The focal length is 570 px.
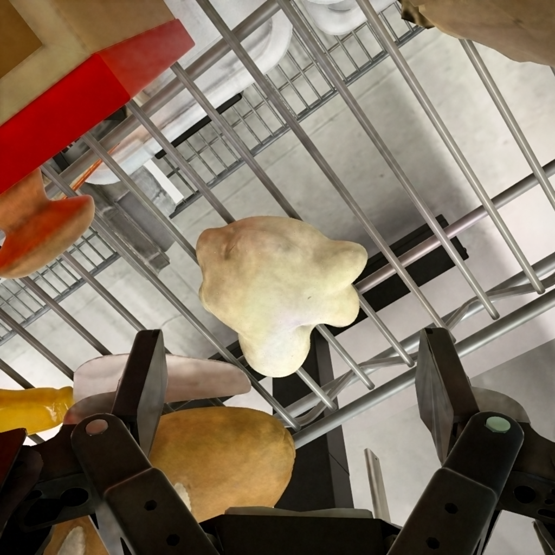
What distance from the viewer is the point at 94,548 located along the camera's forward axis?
0.22 meters

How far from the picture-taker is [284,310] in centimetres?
19.5

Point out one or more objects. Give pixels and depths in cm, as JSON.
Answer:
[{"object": "white plush toy", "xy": [295, 288], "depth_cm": 19.0}]

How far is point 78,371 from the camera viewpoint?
0.24m

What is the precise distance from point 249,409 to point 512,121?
14.6 cm

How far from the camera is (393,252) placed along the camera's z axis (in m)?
0.92

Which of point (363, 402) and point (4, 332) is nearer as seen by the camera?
point (363, 402)

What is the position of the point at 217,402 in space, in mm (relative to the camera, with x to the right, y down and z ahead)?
(-27, 55, 254)

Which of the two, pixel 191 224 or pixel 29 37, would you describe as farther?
pixel 191 224

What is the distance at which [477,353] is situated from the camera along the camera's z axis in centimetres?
112.9

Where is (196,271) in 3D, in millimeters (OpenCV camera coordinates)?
(-148, -11, 1044)

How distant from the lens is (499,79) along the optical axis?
0.89 meters

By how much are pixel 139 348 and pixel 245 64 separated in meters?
0.10

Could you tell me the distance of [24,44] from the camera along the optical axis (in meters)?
0.17

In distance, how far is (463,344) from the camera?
23.4 centimetres

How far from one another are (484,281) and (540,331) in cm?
16.7

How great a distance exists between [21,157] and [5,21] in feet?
0.31

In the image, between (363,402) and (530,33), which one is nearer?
(530,33)
